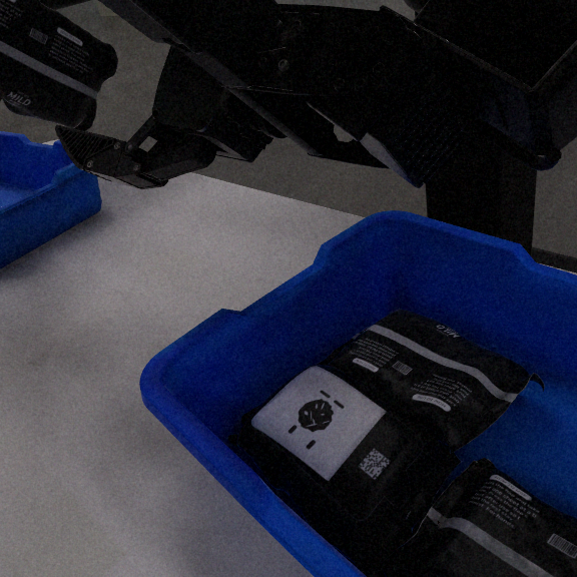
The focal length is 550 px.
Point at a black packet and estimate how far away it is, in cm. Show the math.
Position in the image: (339, 423)
Edges: (267, 397), (418, 520)
Size in the image = √((418 - 267)² + (520 - 397)²) = 195 px
Actual size ≈ 11.1 cm
Distance from the camera = focal length · actual size / size in the image = 550 · 11.1 / 195 = 31.3 cm
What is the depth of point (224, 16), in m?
0.23
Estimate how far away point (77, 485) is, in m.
0.36
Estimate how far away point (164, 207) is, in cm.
69.0
